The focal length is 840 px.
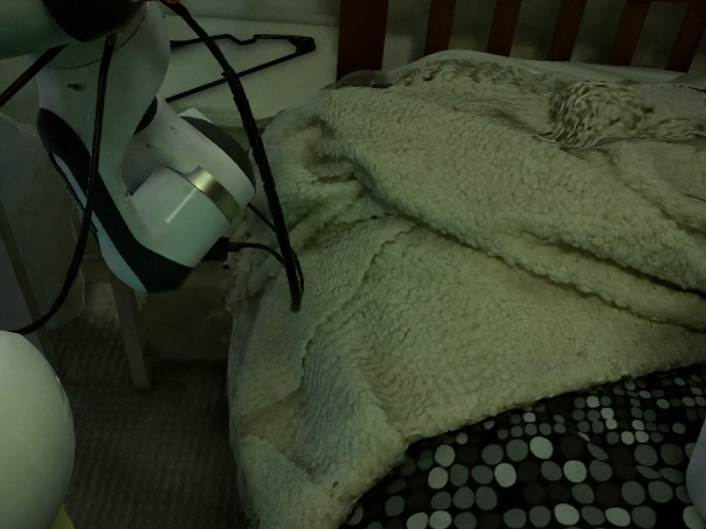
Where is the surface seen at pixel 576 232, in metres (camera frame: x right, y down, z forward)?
(0.229, -0.033, 0.849)

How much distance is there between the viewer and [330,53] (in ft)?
4.529

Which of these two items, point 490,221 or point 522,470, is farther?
point 490,221

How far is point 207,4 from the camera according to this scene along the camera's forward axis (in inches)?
56.23

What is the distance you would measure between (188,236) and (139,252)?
0.177ft

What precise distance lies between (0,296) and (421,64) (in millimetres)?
865

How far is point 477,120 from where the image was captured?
3.263 feet

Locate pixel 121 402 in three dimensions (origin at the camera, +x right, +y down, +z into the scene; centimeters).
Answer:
(-45.9, 27.5, 169.3)

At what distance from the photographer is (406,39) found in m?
1.467

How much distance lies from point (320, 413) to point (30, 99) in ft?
3.340

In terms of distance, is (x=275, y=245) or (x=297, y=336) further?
(x=275, y=245)

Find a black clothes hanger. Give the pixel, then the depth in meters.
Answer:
(308, 44), 1.384 meters

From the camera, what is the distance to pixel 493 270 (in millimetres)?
898

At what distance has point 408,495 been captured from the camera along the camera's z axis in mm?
787

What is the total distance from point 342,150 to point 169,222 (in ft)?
0.820

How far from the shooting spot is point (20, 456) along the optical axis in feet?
0.997

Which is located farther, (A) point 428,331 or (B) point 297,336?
(B) point 297,336

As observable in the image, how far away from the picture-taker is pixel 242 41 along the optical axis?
4.494ft
